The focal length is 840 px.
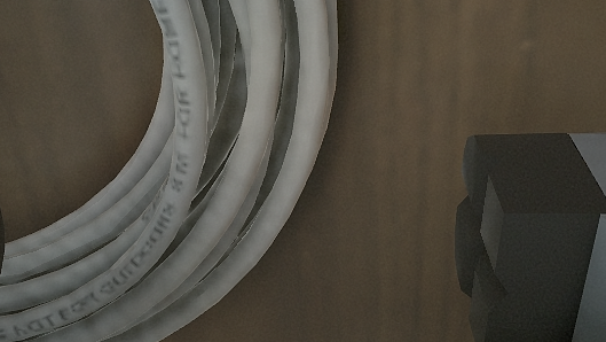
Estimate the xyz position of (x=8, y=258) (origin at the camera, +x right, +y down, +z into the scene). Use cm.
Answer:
(-5.4, 1.6, 15.5)

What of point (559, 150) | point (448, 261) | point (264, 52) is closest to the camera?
point (559, 150)

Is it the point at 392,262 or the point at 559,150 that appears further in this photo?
the point at 392,262

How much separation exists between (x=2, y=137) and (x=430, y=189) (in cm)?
8.3

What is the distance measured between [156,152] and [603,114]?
0.272ft

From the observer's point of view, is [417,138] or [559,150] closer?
[559,150]

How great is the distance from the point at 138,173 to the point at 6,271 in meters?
0.031

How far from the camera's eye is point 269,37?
0.395 feet

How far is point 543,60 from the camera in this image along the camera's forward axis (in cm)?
15.2

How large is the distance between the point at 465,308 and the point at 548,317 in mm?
106

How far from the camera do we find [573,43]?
0.150 meters

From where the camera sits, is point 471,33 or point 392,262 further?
point 392,262

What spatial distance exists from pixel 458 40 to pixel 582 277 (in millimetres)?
81

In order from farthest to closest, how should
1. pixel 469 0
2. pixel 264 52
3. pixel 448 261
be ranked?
pixel 448 261, pixel 469 0, pixel 264 52

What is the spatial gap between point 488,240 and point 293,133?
2.43 inches

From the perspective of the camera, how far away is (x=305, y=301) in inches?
7.13

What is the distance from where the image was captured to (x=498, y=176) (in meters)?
0.078

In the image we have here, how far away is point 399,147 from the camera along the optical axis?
0.161 m

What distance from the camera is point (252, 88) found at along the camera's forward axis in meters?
0.125

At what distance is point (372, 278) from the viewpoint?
17.8 cm

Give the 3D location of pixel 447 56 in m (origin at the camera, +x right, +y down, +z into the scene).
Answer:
(0.026, -0.021, 0.151)

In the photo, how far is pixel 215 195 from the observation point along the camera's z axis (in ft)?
0.443

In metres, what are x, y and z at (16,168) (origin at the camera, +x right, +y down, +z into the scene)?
(-0.056, -0.001, 0.163)
